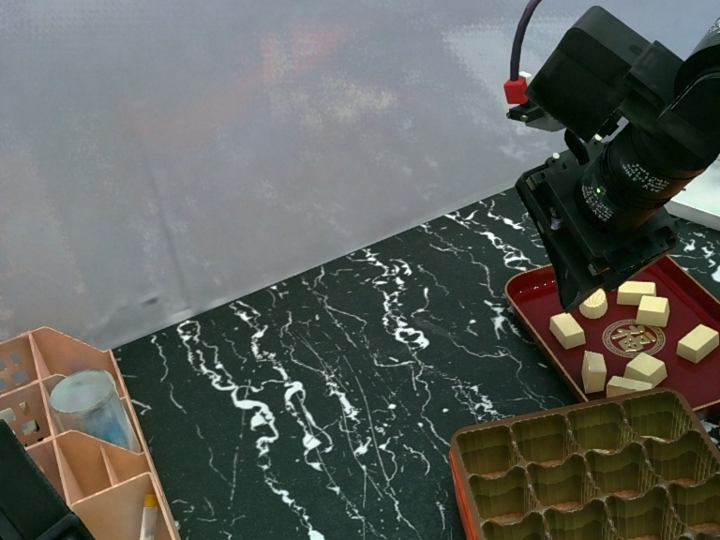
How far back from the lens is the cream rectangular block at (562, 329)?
around 32.9 inches
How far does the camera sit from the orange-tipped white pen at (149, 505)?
around 26.2 inches
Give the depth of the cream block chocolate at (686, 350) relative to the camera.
around 31.2 inches
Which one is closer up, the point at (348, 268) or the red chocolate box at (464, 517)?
the red chocolate box at (464, 517)
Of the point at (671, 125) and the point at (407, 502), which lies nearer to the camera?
the point at (671, 125)
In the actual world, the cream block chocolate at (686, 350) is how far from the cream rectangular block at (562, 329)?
around 4.3 inches
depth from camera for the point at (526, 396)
around 31.4 inches
